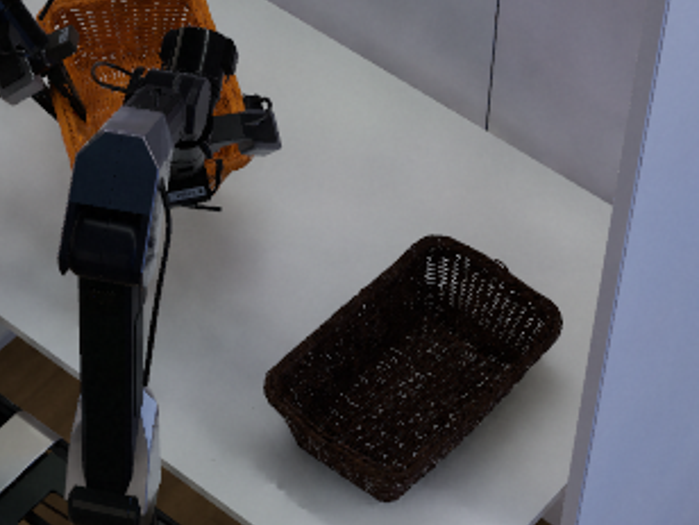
So how far is the spot at pixel [479, 246] from the dark brown basket seen at [343, 335]? around 0.8 feet
What is the depth value of the dark brown basket seen at [343, 335]? around 7.5 feet
distance from camera to the spot at pixel [384, 55]? around 8.7 feet
